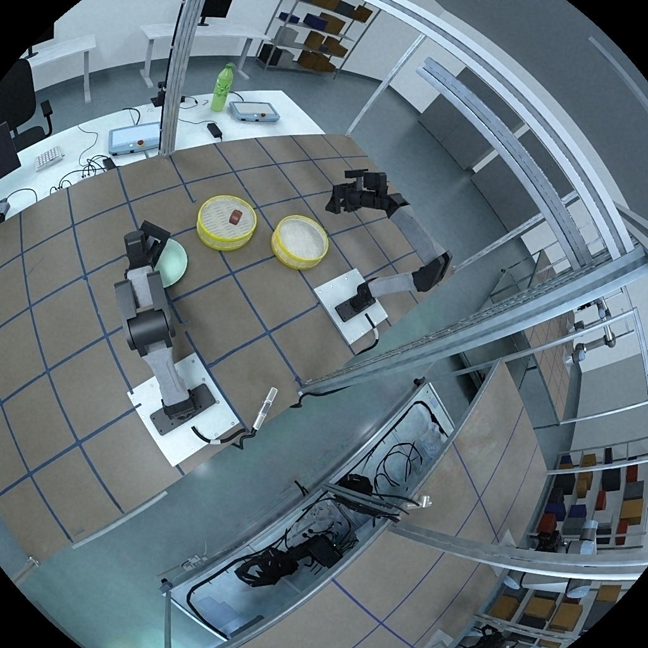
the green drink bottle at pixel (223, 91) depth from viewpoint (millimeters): 1156
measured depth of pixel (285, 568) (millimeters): 1171
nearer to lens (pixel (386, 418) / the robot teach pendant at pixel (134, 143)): robot teach pendant at pixel (134, 143)
